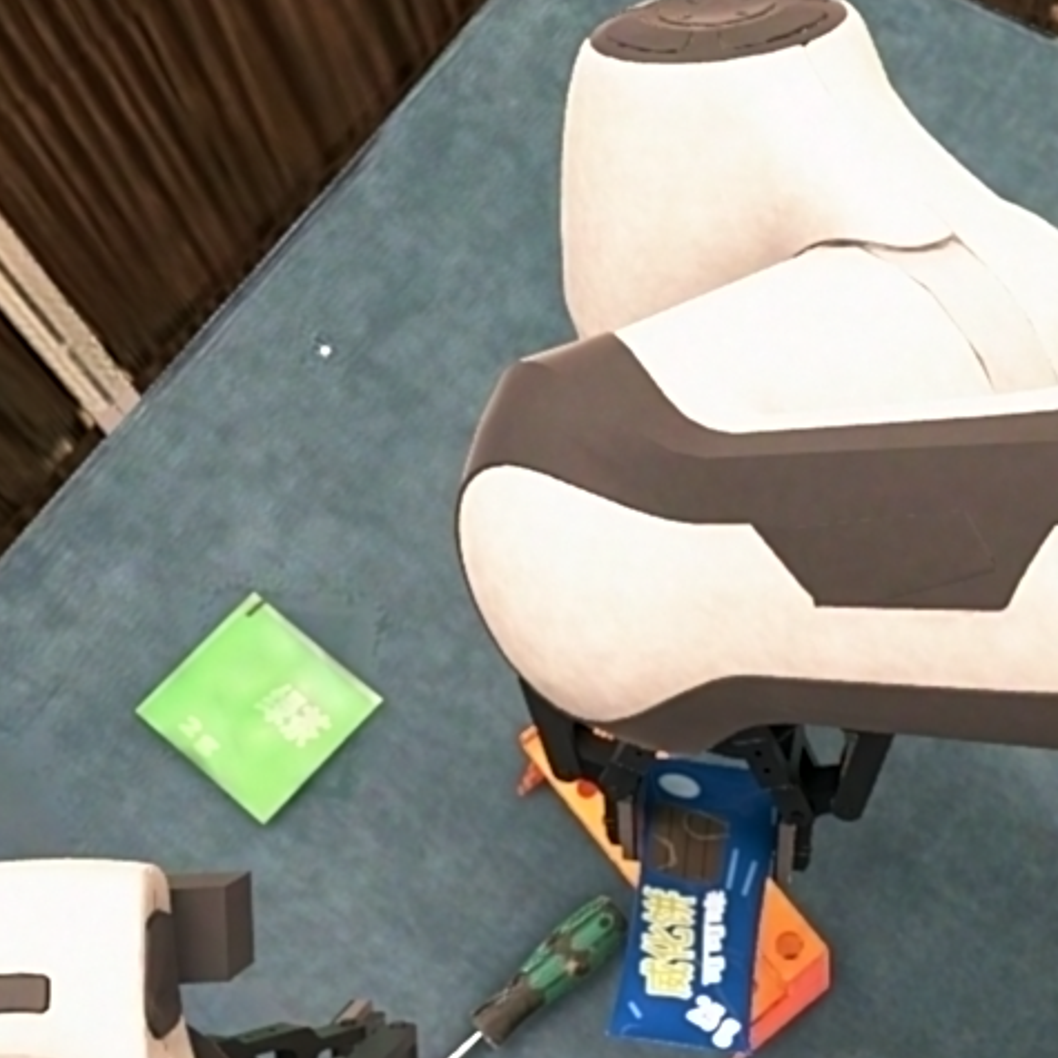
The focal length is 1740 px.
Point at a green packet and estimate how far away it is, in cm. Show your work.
Pixel: (270, 738)
Edges: (200, 766), (316, 645)
Size in pixels = √((316 − 200)² + (766 − 645)²) = 168 px
Actual size ≈ 8.5 cm
Distance = focal length × actual size / size in pixels = 1740 × 8.5 / 168 = 88.0 cm
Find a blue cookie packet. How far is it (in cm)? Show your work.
Pixel: (709, 840)
Edges: (679, 1044), (719, 764)
Size in pixels = √((719 − 679)² + (1044 − 764)²) = 283 px
Actual size ≈ 10.8 cm
Distance = focal length × actual size / size in pixels = 1740 × 10.8 / 283 = 66.4 cm
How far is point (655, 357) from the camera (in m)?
0.386
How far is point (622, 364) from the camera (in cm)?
38.2
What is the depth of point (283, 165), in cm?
154.3
